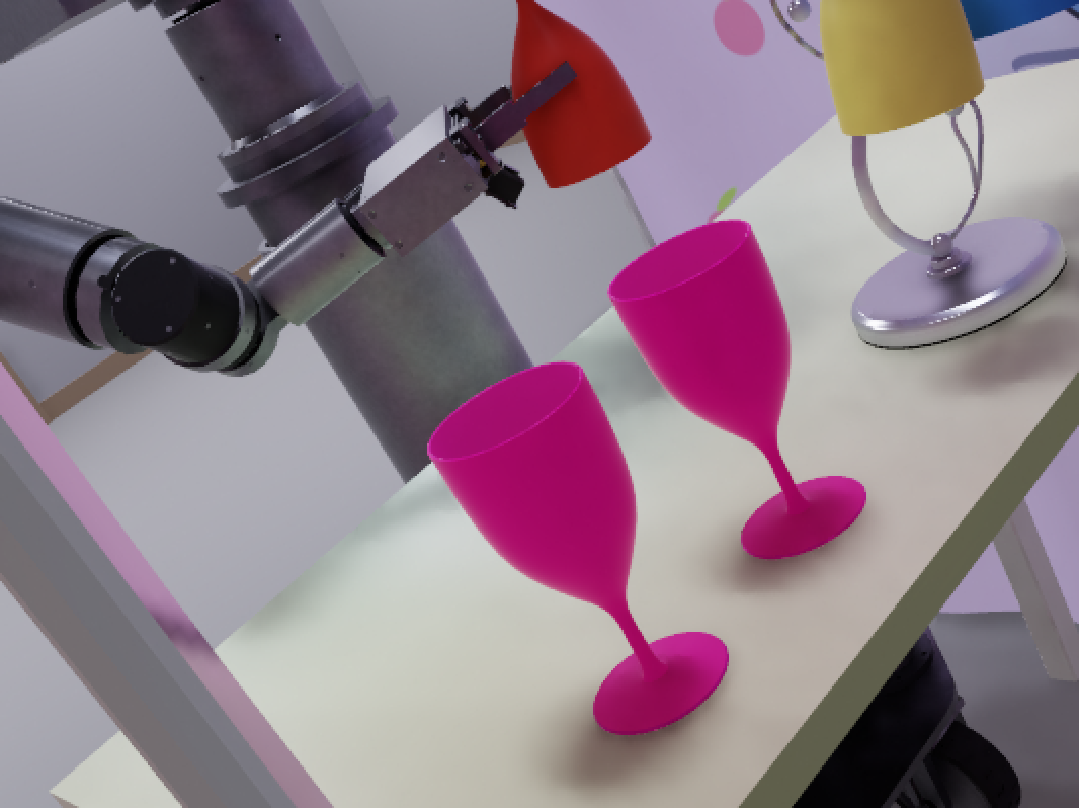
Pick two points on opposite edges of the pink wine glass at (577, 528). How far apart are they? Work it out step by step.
Real span ≈ 18.5 cm
Opposite edges: (489, 386), (692, 711)
Span in the image = √((692 − 489)² + (711 − 386)²) = 383 px
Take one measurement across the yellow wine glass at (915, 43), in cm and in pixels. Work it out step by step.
Real span ≈ 7.8 cm
Opposite edges: (826, 66), (969, 30)
Span in the image = √((969 − 826)² + (66 − 30)²) = 147 px
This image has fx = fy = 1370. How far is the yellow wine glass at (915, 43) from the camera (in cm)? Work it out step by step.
Depth = focal length × real span / span in the image = 1370 × 7.8 / 147 = 72.7 cm
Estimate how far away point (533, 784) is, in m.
0.669
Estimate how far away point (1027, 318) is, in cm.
85.2
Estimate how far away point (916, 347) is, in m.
0.886
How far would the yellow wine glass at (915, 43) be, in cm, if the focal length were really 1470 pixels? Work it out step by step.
Depth = focal length × real span / span in the image = 1470 × 7.8 / 147 = 78.0 cm
